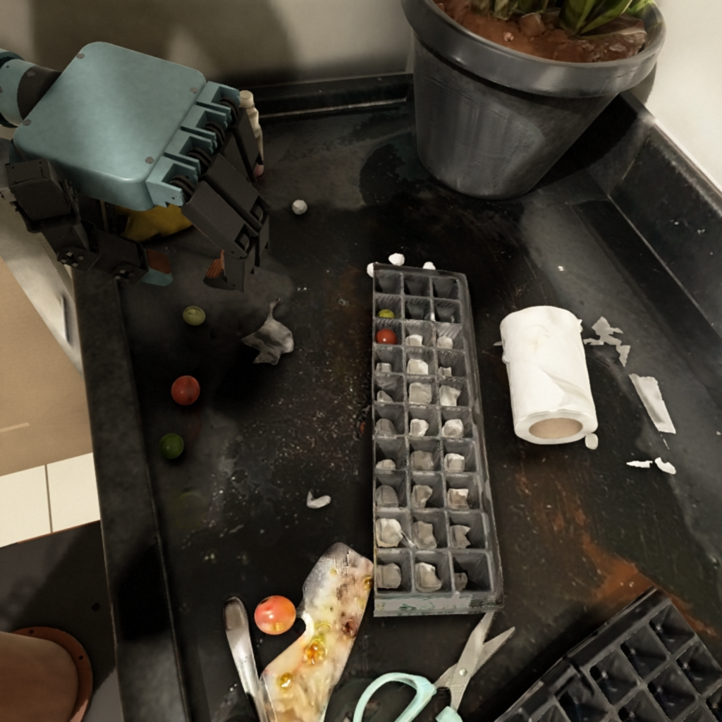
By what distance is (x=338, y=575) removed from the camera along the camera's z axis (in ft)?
1.24

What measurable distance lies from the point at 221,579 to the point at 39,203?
271 millimetres

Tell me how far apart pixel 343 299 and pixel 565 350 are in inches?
8.12

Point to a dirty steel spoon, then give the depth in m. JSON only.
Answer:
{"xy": [246, 674], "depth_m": 0.336}

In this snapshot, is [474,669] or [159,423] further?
[159,423]

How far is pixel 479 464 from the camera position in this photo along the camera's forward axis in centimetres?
39.6

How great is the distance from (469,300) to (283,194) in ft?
0.79

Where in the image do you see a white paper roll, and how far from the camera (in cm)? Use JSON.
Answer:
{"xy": [538, 357], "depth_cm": 43.2}

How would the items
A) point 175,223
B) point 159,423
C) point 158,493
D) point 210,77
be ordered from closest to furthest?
point 158,493, point 159,423, point 175,223, point 210,77

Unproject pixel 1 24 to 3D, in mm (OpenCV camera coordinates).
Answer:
(-333, -311, 489)

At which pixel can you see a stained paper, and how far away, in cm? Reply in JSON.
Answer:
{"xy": [295, 690], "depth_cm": 33.8}

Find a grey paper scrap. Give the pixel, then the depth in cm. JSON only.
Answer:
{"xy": [268, 341], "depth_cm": 46.8}

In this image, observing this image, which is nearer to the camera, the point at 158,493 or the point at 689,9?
the point at 158,493

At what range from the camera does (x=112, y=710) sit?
2.576 feet

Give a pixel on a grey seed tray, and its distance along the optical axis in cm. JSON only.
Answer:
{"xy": [417, 290], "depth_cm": 50.0}

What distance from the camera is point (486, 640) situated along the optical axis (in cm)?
37.0

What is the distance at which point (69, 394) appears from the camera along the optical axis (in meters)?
1.03

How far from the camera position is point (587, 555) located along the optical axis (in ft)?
1.34

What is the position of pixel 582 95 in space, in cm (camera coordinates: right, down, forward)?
(18.9, -22.6, 45.0)

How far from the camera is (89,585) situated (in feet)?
2.84

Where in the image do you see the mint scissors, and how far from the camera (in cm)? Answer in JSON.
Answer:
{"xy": [457, 673], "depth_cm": 35.4}

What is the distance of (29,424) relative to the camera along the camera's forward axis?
1.07 metres

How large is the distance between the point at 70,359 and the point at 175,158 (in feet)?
2.40
